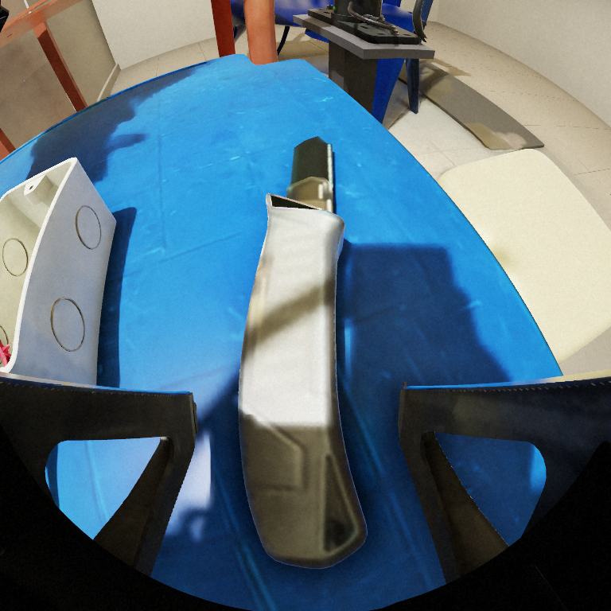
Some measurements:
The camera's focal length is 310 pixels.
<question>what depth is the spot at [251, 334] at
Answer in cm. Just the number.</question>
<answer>9.2</answer>
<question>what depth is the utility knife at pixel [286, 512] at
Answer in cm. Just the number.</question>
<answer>6.9</answer>
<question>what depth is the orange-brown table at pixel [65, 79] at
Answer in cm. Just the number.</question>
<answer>76.7</answer>
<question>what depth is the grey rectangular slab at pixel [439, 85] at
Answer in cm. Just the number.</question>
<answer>115.0</answer>
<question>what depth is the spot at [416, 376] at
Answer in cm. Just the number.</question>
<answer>10.3</answer>
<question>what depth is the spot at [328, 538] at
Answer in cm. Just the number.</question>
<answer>6.6</answer>
